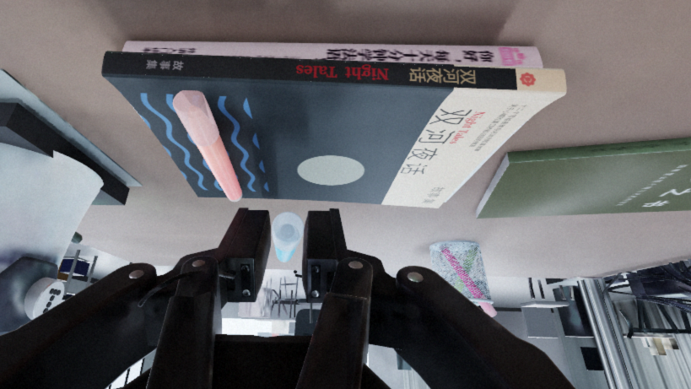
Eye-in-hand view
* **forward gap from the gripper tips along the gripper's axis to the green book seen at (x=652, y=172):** 0.151 m
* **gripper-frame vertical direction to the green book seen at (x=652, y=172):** down
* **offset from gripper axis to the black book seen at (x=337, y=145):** right: 0.028 m, up: 0.031 m
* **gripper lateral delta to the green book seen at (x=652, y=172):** right: 0.323 m
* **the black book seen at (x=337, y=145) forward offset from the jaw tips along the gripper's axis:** 0.052 m
